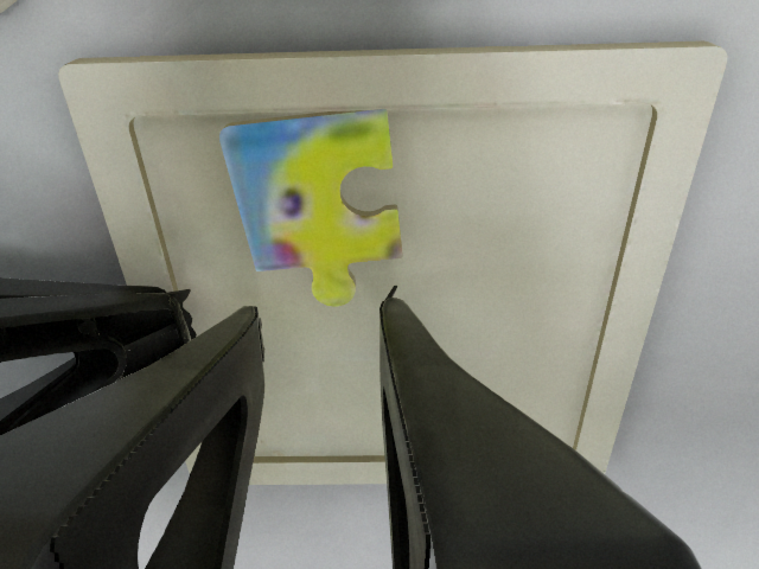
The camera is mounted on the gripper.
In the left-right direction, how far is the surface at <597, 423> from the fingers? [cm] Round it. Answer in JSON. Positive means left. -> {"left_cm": -6}
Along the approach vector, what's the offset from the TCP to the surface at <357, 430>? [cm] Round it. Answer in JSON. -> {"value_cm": 1}
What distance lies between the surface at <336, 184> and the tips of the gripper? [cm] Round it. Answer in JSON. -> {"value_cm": 3}
